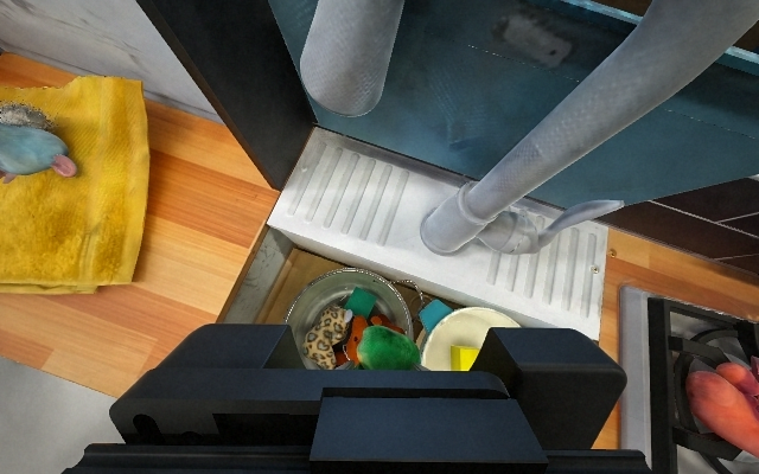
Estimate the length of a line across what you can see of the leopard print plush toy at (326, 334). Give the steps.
Actual size ≈ 3.5 cm
Opposite edges: (311, 329), (341, 340)
Size in pixels = √((341 − 311)² + (340 − 329)²) = 32 px
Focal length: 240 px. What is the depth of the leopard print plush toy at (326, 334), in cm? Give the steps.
Distance from the camera = focal length × actual size ÷ size in pixels = 240 × 3.5 ÷ 32 = 26.2 cm
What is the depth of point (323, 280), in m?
0.26
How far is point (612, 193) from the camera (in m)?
0.16
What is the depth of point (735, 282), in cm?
23.8
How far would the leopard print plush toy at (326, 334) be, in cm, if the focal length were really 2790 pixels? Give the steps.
Distance from the camera = focal length × actual size ÷ size in pixels = 2790 × 3.5 ÷ 32 = 305.2 cm
